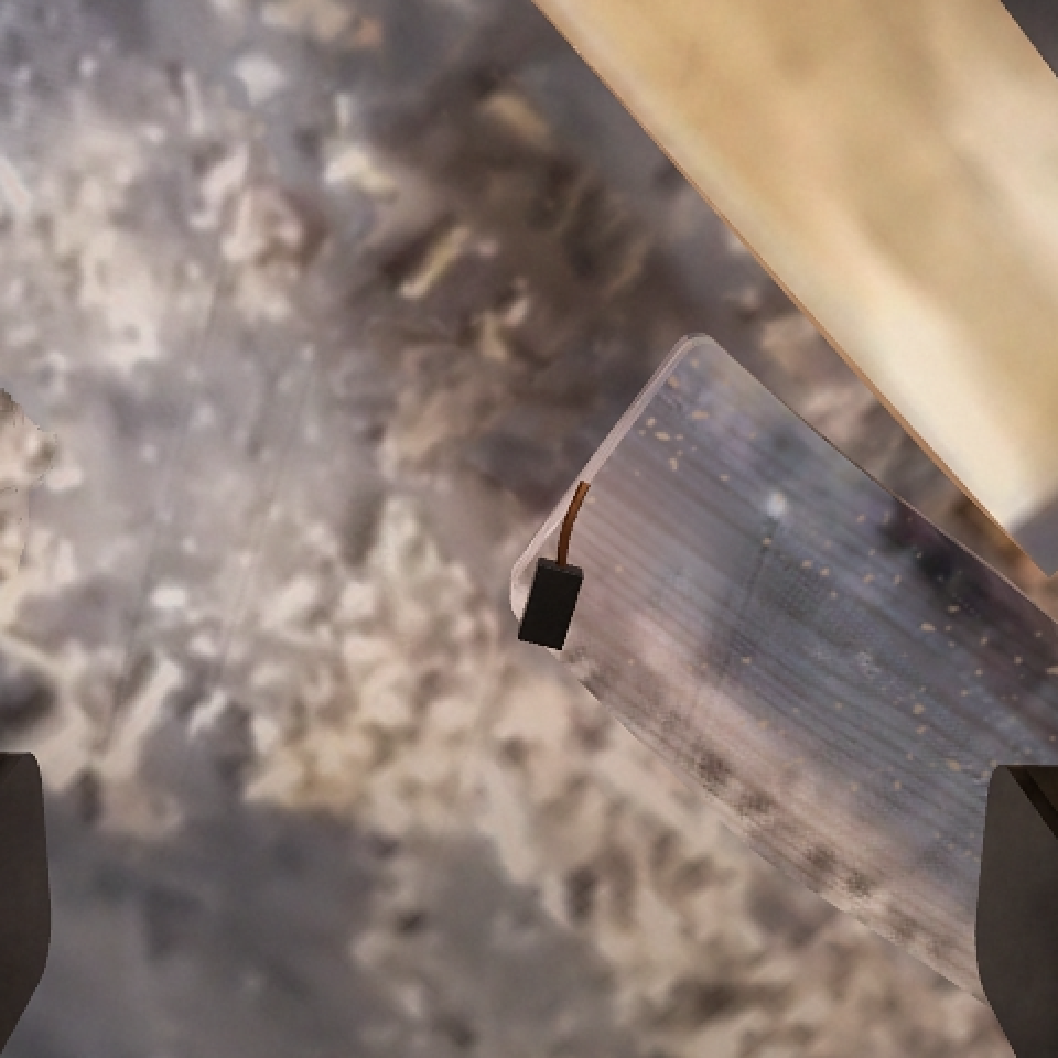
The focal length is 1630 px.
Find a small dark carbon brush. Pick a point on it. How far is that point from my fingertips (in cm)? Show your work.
Where the fingertips would meet: at (513, 826), depth ≈ 15.4 cm
Small dark carbon brush: at (549, 605), depth ≈ 27.5 cm
Ahead = object depth − fingertip depth = 27.5 − 15.4 = 12.1 cm
Right of the fingertips ≈ 0.6 cm
Down from the fingertips ≈ -1.5 cm
Distance = √(ahead² + right² + down²) = √(12.1² + 0.6² + (-1.5)²) = 12.2 cm
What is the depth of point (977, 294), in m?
0.21
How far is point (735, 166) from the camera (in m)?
0.20
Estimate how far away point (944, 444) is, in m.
0.21
